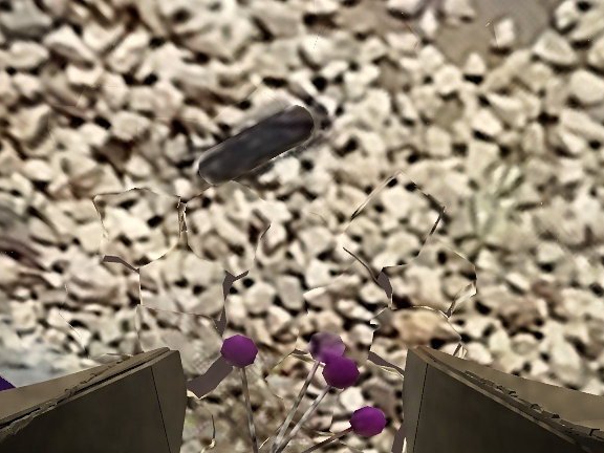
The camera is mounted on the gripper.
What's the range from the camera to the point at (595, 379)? 109 mm
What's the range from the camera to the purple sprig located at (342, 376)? 112 mm
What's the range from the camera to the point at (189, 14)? 97 mm
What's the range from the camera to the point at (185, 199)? 112 mm
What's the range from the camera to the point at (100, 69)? 100 mm
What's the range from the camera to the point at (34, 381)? 116 mm
